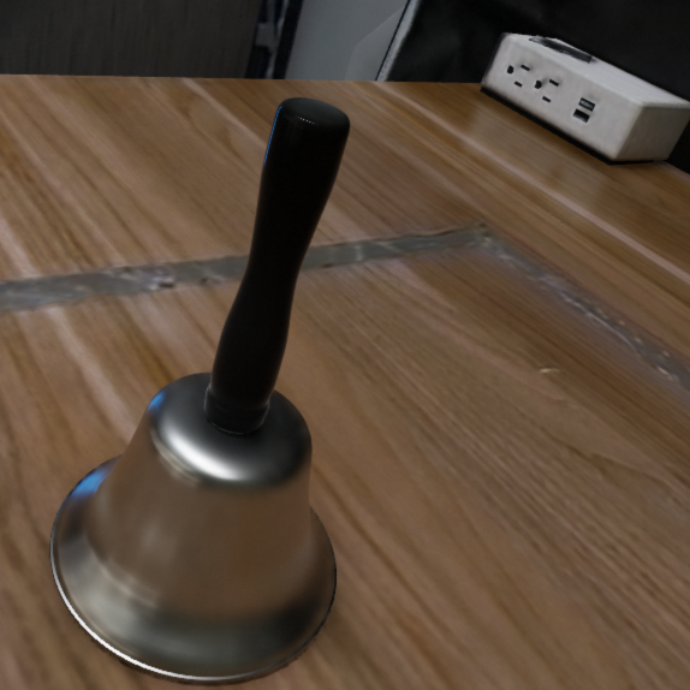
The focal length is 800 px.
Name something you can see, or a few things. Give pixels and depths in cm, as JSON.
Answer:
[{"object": "handbell", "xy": [219, 499], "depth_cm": 17.6}, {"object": "white power outlet box", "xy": [565, 73], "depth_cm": 61.3}]

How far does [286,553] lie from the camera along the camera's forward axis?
19.4 cm

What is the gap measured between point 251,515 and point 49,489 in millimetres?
72

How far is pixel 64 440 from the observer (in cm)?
23.4

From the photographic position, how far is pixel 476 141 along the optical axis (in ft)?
1.86

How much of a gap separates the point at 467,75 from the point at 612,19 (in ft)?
0.52

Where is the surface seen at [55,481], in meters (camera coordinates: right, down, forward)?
(-0.082, 0.039, 0.220)

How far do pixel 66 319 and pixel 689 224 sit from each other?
1.368ft

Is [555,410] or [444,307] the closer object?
[555,410]

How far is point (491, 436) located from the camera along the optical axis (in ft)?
0.97

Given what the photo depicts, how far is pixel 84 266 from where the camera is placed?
31.1 centimetres

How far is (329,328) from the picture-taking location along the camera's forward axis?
12.77 inches

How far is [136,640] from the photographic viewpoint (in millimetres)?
184

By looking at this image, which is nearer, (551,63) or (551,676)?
(551,676)

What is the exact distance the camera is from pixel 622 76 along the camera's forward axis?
2.072ft

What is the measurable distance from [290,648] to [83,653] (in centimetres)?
5.0

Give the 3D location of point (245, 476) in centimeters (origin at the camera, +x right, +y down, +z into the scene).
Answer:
(-2.2, 2.9, 17.7)

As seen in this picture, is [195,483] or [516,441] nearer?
[195,483]
